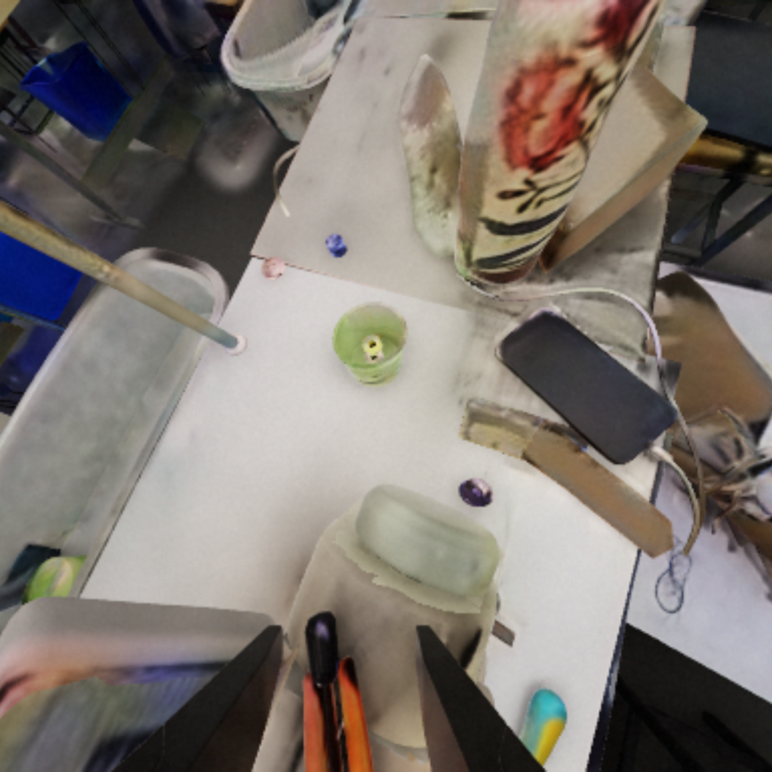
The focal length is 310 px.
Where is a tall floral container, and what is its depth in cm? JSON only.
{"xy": [513, 135], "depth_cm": 20.0}
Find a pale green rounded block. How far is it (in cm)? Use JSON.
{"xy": [417, 527], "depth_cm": 14.3}
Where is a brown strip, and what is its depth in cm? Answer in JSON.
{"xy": [575, 469], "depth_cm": 30.4}
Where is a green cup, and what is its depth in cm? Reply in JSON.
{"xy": [389, 330], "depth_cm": 35.6}
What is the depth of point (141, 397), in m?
0.643
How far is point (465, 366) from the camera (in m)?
0.354
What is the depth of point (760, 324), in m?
0.558
